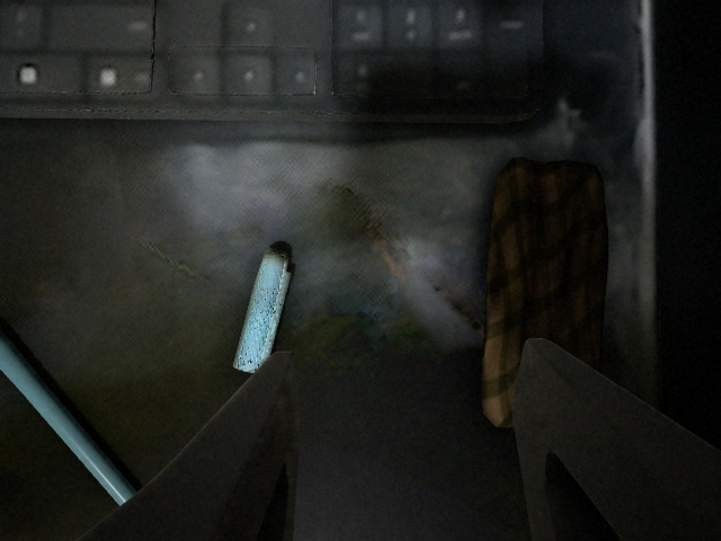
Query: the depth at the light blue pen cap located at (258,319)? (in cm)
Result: 22.8 cm
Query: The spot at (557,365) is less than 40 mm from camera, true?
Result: nope
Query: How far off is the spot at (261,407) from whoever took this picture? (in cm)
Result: 6.2 cm
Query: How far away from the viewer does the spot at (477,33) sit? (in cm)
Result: 23.1 cm
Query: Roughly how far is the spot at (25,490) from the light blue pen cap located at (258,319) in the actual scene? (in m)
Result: 0.120 m
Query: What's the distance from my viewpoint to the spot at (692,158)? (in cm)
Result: 21.7 cm
